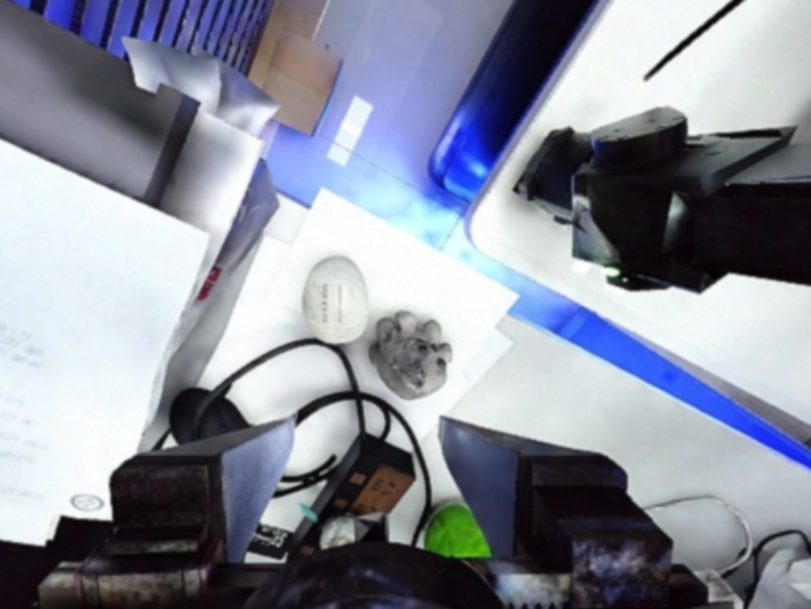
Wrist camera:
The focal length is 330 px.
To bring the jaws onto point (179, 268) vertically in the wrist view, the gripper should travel 8cm up.
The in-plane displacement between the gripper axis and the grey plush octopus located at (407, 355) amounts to 4cm right and 0cm up.
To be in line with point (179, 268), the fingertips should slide 11cm left.
